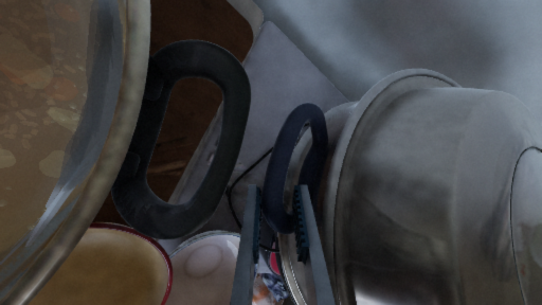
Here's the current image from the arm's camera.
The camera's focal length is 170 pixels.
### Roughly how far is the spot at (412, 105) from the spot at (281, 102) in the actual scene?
0.275 metres

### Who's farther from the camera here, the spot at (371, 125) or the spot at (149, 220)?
the spot at (371, 125)

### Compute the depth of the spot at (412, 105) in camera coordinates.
0.147 metres

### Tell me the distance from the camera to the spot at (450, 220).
0.096 metres

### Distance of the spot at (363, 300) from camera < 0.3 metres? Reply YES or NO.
YES

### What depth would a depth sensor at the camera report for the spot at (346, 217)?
0.128 metres

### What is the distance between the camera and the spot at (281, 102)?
0.391 metres

